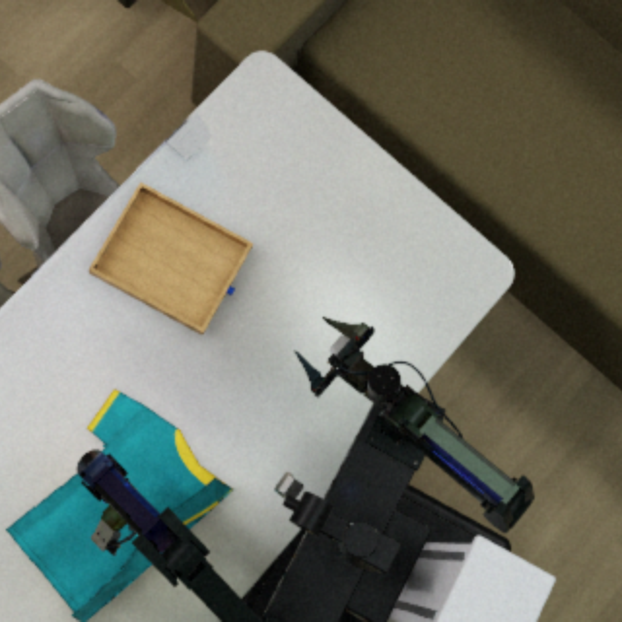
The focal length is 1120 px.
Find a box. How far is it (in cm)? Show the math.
Location: (181, 280)
Opposite edges: (114, 227), (233, 292)
Size in the image = √((233 − 114)² + (292 − 227)²) = 136 px
Actual size ≈ 29.8 cm
Distance = focal length × actual size / size in the image = 1120 × 29.8 / 136 = 245.4 cm
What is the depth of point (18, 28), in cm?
335.5
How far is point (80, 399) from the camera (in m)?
2.410
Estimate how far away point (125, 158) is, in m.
3.305
